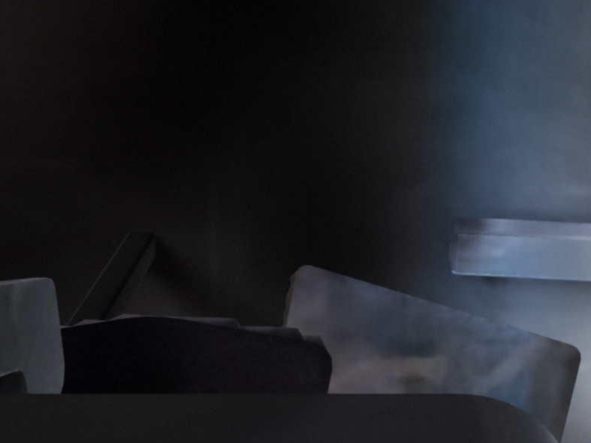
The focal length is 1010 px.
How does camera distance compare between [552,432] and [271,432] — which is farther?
[552,432]

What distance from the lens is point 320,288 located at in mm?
777

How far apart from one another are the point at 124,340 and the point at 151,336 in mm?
17

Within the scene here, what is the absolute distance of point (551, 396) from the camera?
0.780 meters

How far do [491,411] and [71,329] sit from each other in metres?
0.593

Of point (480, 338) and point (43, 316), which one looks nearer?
point (43, 316)

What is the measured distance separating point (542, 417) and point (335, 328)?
178mm

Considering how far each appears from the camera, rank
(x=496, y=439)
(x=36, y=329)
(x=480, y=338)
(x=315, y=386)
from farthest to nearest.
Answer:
(x=480, y=338) > (x=315, y=386) > (x=36, y=329) > (x=496, y=439)

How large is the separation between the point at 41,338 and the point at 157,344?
0.495 metres

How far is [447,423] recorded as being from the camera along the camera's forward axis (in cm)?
4.6

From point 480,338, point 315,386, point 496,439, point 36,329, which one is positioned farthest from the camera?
point 480,338

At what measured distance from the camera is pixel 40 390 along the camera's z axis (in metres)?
0.123

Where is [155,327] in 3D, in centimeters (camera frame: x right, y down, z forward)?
(-8.4, 6.4, 61.1)

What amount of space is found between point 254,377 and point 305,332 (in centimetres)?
17.9

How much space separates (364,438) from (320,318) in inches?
28.97

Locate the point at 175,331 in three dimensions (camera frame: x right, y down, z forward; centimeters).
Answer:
(-7.1, 6.6, 60.9)

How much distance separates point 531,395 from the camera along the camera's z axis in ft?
2.539

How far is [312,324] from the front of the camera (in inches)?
30.79

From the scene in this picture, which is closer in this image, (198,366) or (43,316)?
(43,316)

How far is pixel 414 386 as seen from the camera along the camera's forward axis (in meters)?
0.773

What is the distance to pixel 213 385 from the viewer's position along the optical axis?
0.612m

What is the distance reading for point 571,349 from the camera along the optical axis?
77.7 centimetres

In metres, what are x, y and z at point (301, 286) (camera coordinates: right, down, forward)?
(0.005, 0.051, 0.785)
